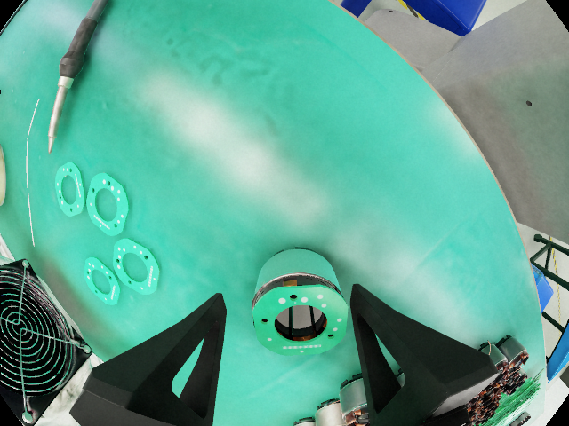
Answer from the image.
Question: Of the point at (516, 319) and the point at (340, 98), which lies nearer to the camera?
Answer: point at (340, 98)

Question: what depth is the green ring board at (92, 264) at
Measure in m.
Answer: 0.137

Question: For this image, determine the depth of the point at (124, 172). Measure in m.
Answer: 0.122

Question: Along the viewing direction, how far away is the point at (261, 221) (m)?
Answer: 0.128

Question: Is the point at (152, 119) farther from the camera than the point at (42, 259), or is it the other way around?
Answer: point at (42, 259)

